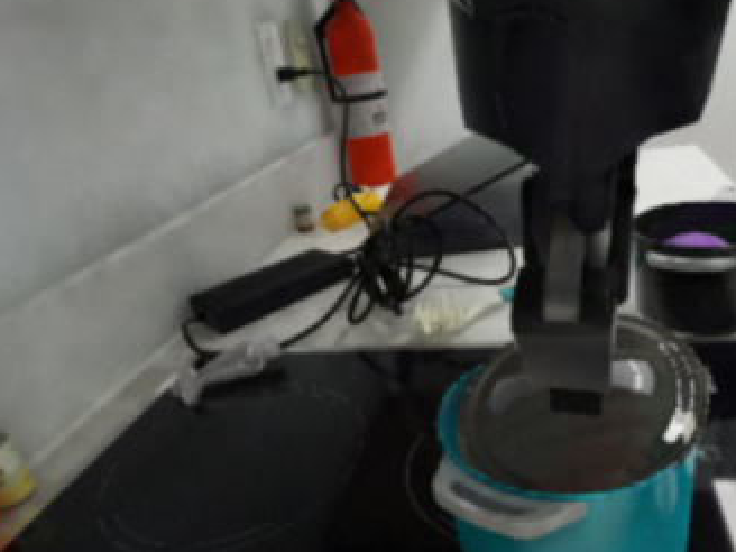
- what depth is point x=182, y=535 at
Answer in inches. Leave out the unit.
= 14.0
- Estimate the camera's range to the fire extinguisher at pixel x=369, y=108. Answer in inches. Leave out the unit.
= 41.7
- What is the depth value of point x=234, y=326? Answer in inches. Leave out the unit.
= 24.5
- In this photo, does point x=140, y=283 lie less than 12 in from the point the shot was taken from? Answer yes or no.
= no
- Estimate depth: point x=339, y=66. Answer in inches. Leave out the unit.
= 41.0
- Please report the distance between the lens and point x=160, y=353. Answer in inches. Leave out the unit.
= 23.9
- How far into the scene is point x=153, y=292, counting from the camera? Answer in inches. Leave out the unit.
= 24.0
